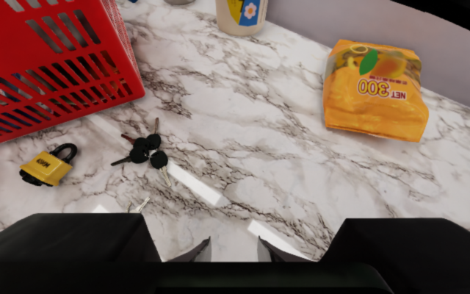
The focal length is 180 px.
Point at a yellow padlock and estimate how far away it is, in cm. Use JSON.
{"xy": [53, 166], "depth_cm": 26.0}
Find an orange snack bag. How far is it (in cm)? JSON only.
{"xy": [360, 86], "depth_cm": 28.7}
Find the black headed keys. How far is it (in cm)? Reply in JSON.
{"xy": [156, 159], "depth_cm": 28.3}
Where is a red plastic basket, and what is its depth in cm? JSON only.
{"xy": [24, 42], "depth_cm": 19.7}
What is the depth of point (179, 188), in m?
0.272
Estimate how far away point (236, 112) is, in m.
0.331
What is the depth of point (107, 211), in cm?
25.8
